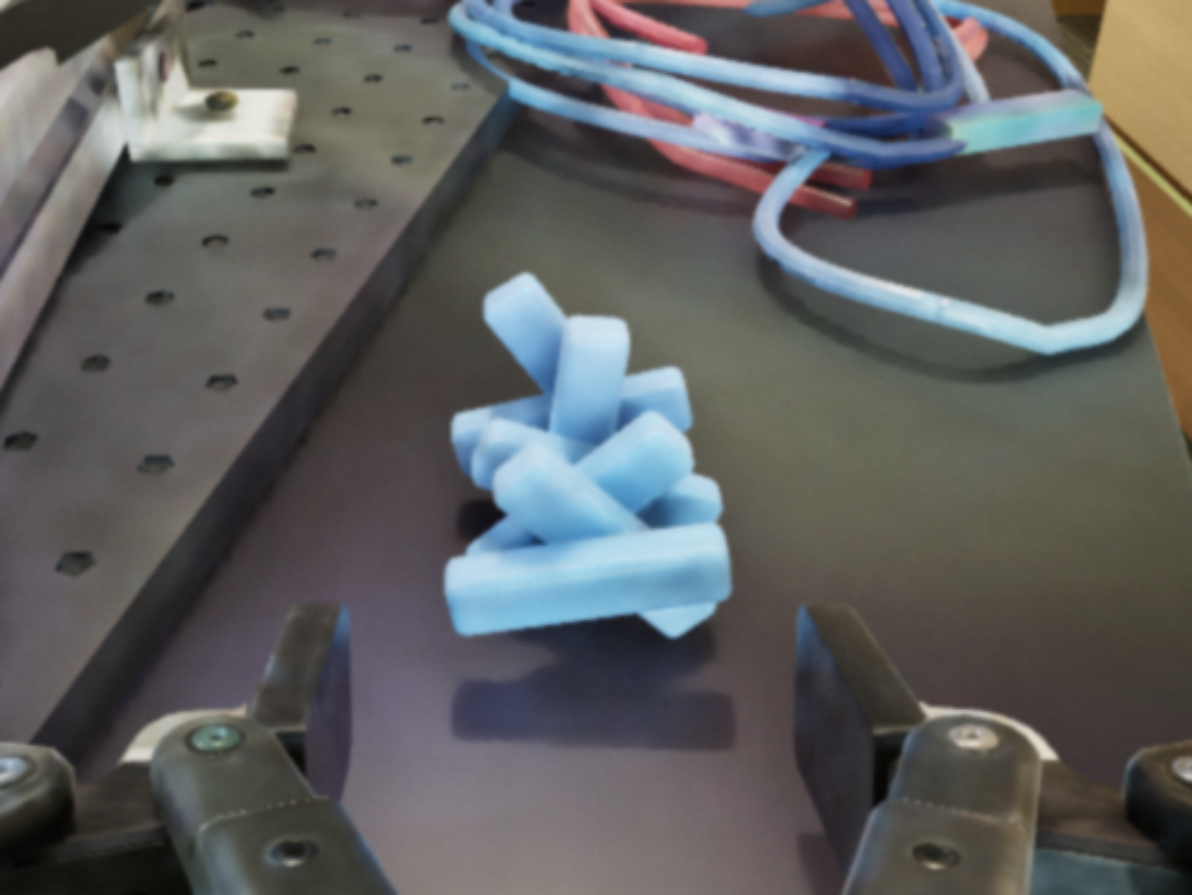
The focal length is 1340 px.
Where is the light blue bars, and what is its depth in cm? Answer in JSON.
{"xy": [664, 563], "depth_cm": 18.5}
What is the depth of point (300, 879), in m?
0.096
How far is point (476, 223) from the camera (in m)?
0.327
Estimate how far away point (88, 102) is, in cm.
32.6
